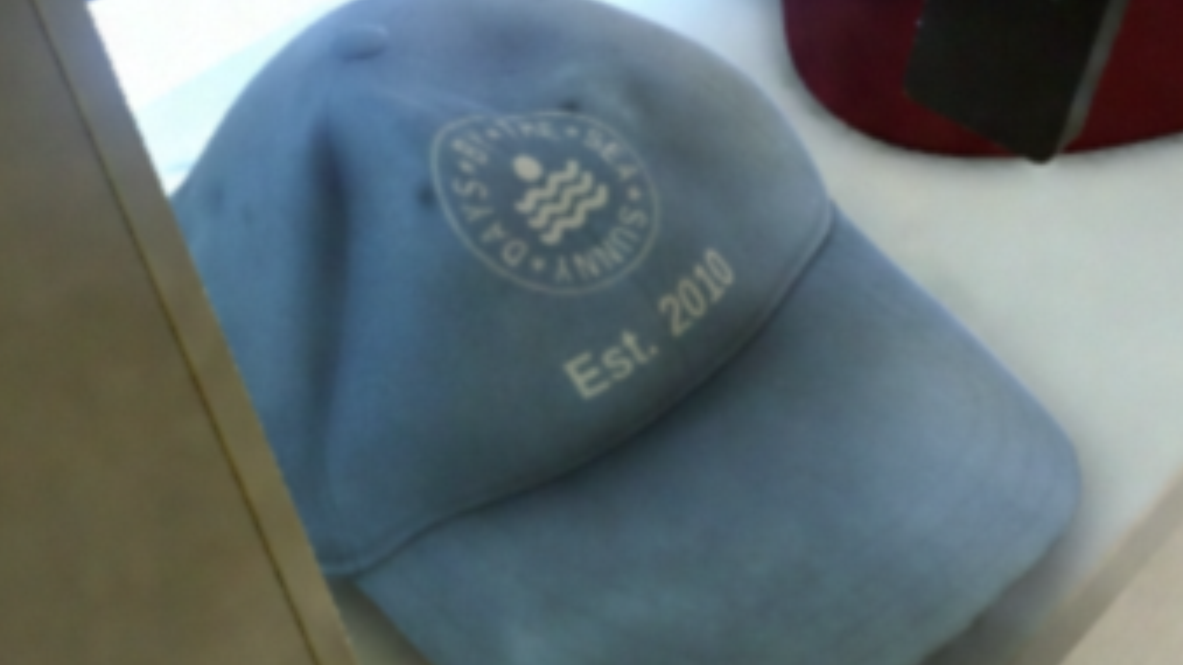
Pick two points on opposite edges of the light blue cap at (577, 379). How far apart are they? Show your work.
Physical size ≈ 15.8 cm
Endpoints: (350, 580), (817, 168)
Size in pixels = √((817 − 350)² + (580 − 168)²) = 623 px
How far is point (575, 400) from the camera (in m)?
0.43
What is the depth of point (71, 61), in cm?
21.8
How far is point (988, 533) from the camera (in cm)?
41.6
